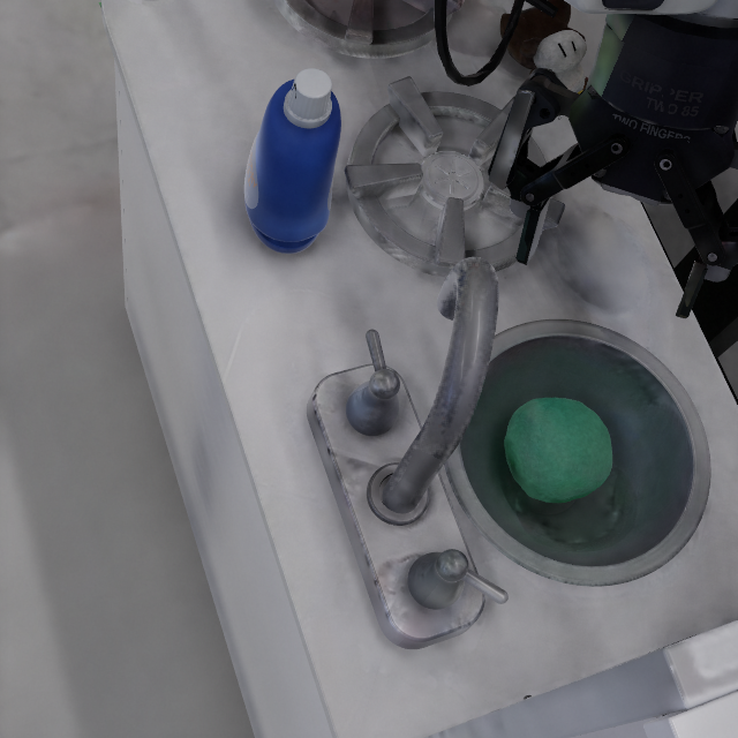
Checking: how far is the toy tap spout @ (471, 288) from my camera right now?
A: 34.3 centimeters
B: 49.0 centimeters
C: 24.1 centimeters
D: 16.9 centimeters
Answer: B
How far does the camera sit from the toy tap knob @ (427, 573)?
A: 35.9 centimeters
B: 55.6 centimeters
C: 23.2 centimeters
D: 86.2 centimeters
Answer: B
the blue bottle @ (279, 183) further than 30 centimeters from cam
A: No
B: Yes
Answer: B
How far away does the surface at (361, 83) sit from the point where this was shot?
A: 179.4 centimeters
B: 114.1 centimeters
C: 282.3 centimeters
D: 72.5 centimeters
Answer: D
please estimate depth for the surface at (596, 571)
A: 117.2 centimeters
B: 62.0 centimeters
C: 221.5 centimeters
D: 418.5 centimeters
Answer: B
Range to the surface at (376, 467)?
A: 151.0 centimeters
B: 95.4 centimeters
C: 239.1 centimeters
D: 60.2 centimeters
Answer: D
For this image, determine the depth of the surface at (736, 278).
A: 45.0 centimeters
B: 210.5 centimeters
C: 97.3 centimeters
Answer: C
